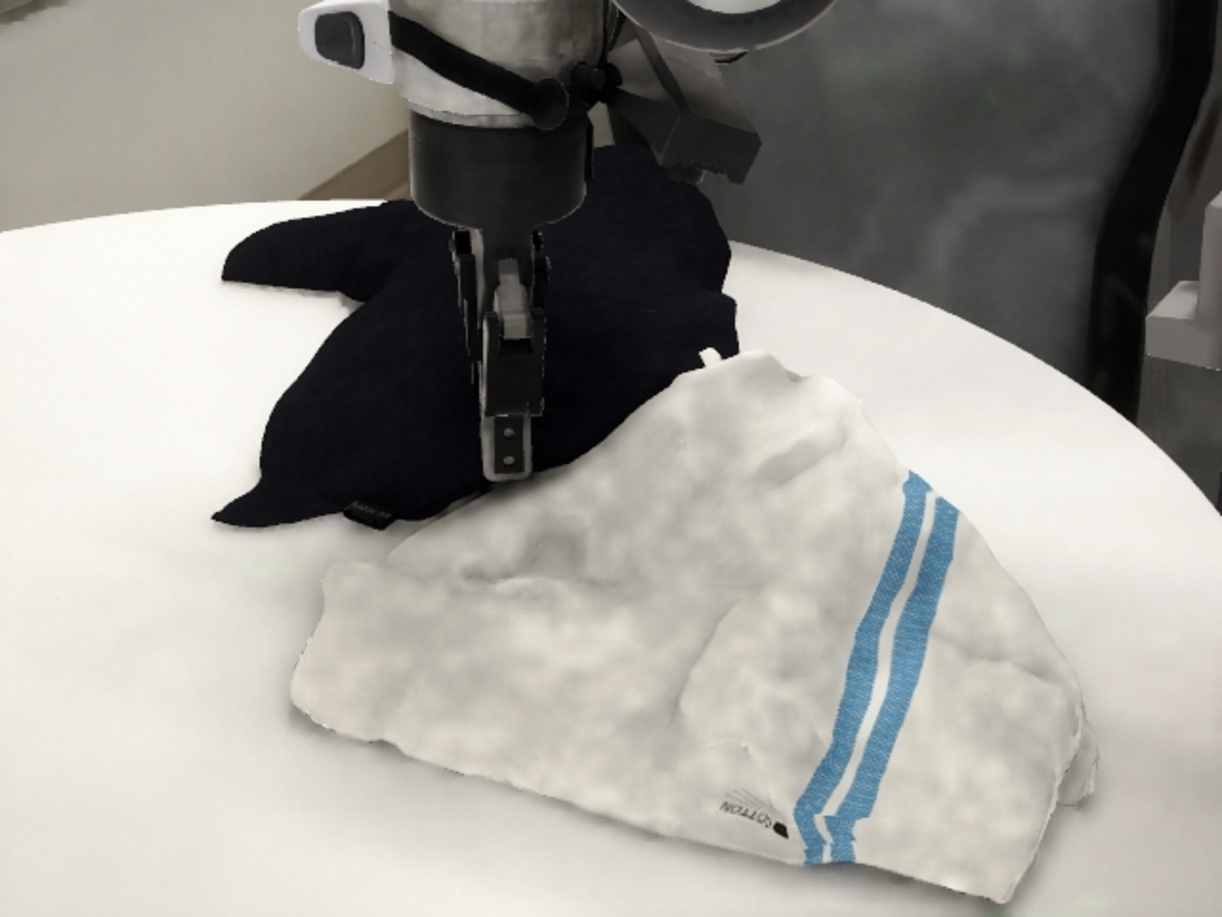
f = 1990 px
Measured across, the white towel seen at 600,595 comes to 288 mm.
